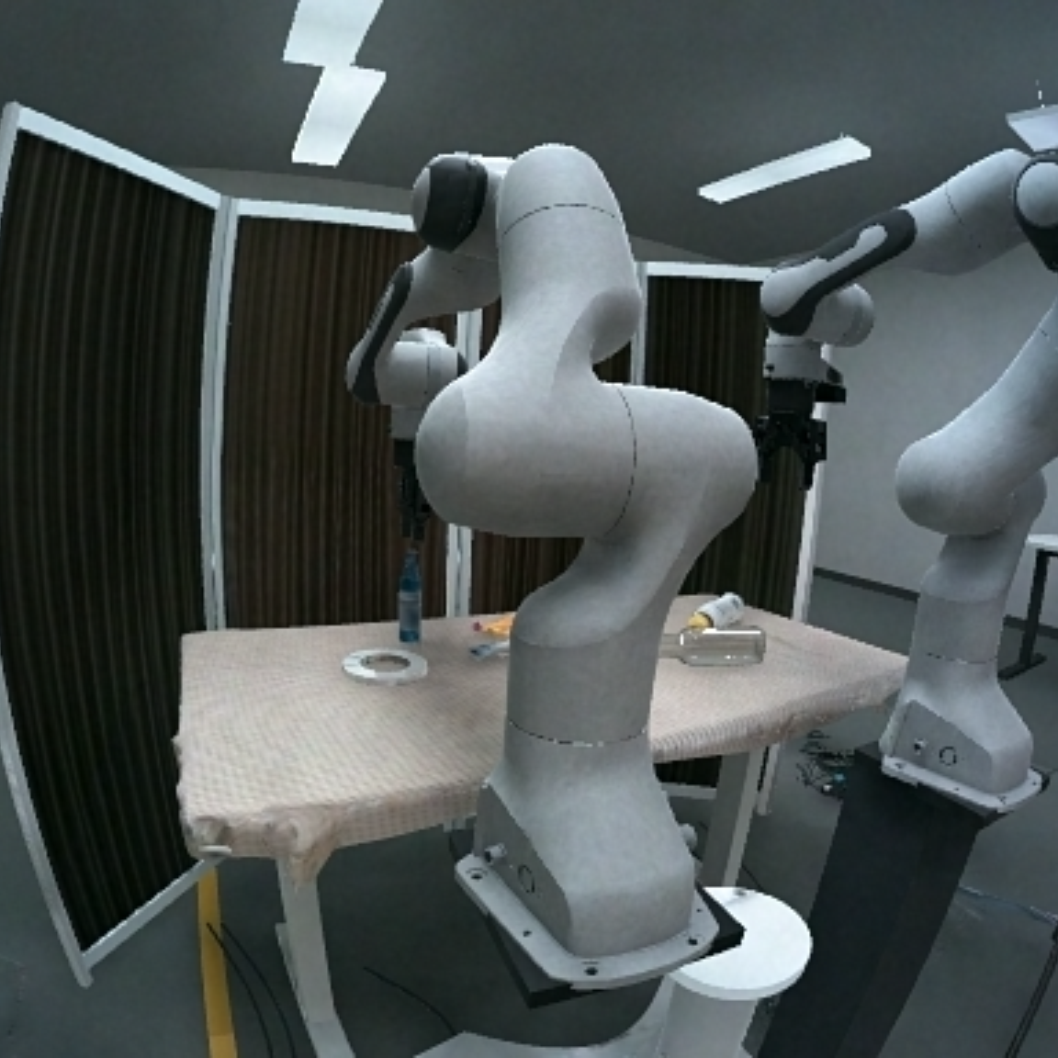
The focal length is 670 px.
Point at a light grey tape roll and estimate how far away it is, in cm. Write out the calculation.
Pixel: (370, 676)
Edges: (341, 668), (427, 668)
Size in pixels = 427 - 341 = 86 px
Real size ~ 12.6 cm
Depth = focal length * real size / size in pixels = 670 * 12.6 / 86 = 98.2 cm
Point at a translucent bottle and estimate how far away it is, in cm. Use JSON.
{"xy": [734, 637], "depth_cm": 106.0}
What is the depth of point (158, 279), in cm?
105.7
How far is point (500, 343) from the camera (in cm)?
45.1
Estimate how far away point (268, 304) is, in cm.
128.7
